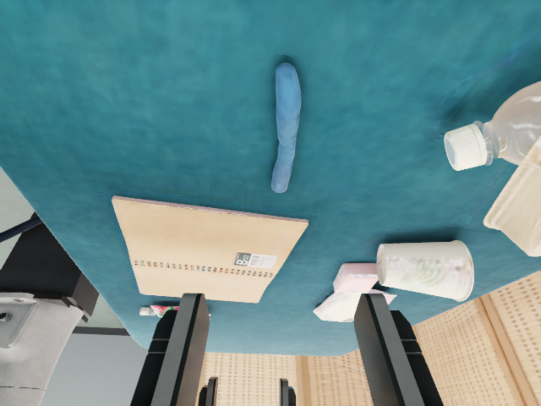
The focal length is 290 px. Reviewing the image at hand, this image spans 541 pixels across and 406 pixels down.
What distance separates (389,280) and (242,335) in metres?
0.573

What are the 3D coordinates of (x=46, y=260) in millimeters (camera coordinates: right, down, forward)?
(-450, 115, 591)

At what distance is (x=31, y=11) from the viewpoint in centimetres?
16.7

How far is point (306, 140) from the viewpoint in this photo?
0.802 feet

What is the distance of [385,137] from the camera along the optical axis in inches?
9.52

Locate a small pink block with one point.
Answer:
(368,273)

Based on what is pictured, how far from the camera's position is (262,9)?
0.166 metres

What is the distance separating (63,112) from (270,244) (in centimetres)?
25.4

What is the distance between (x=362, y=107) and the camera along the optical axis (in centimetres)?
21.9

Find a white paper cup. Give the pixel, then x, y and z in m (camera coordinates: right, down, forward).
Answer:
(407, 265), at (0.163, 0.074, 0.349)

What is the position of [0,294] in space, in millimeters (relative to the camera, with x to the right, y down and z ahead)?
(-483, 164, 525)

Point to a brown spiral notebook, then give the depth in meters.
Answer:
(240,266), 0.429 meters

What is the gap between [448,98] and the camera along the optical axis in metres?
0.213

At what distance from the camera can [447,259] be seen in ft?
1.123

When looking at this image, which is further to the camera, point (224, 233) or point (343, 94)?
point (224, 233)

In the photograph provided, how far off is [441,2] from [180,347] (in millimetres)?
211

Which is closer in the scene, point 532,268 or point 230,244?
point 230,244

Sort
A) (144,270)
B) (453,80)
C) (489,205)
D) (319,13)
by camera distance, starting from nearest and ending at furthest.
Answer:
(319,13)
(453,80)
(489,205)
(144,270)

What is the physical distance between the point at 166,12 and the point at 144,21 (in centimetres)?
1.5

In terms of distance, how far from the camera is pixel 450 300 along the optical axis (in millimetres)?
576
